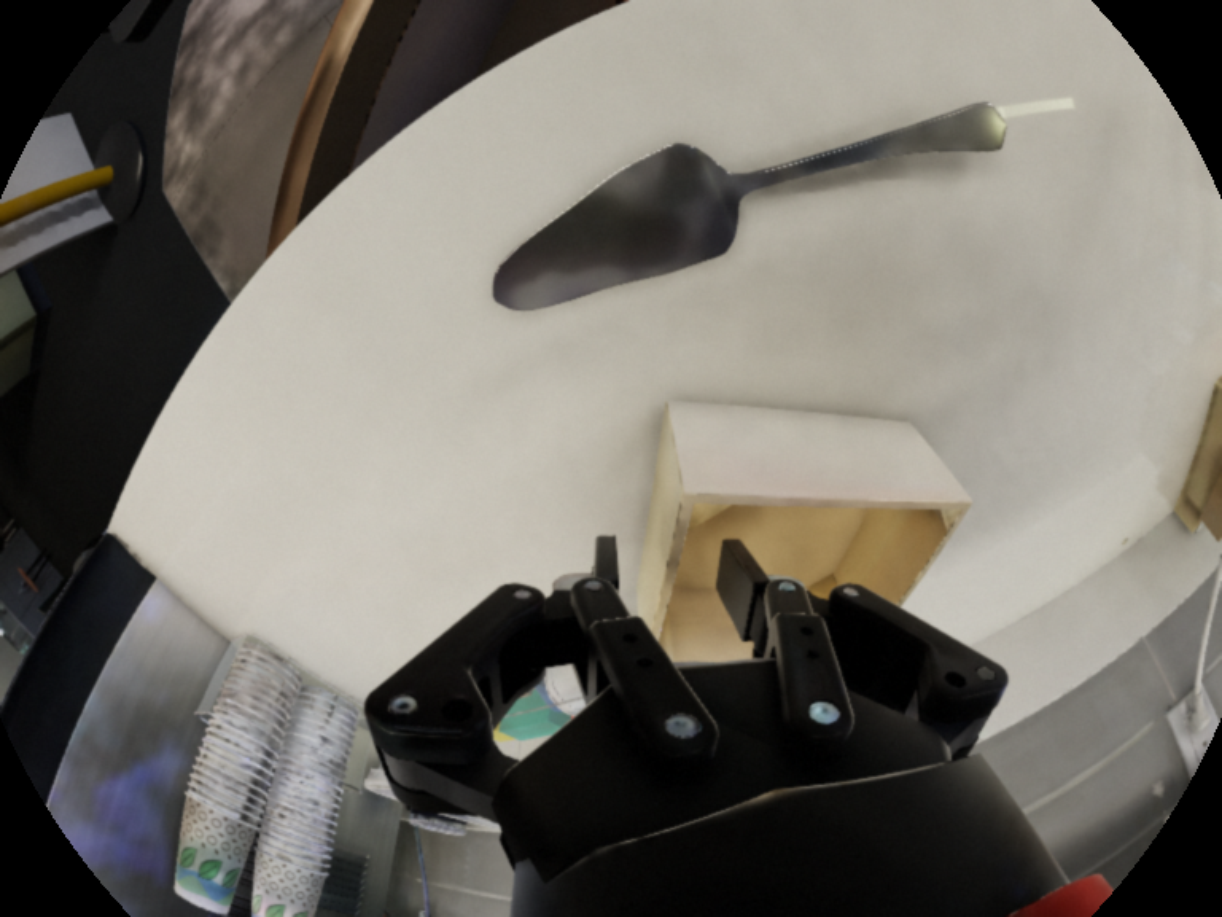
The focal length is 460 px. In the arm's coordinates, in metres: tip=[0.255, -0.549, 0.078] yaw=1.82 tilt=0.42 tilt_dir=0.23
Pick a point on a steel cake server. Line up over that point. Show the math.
Steel cake server: pixel (665, 234)
Going straight down, the gripper lands at: (656, 456)
Gap right in the image ≈ -0.007 m
Gap up in the image ≈ 0.102 m
Image right, in the arm's axes = (cos(yaw), sin(yaw)) = (cos(1.82), sin(1.82)) = (-0.247, 0.969)
Image up, in the arm's axes = (-sin(yaw), cos(yaw)) = (-0.969, -0.247)
Move = gap right × image right + gap up × image up = -0.007 × (-0.247, 0.969) + 0.102 × (-0.969, -0.247) = (-0.097, -0.032) m
Target = tip + move = (0.255, -0.549) + (-0.097, -0.032) = (0.158, -0.581) m
Length of the move = √((-0.097)² + (-0.032)²) = 0.102 m
Lined up before the move (within 0.02 m)? 0.102 ≥ 0.02, so no
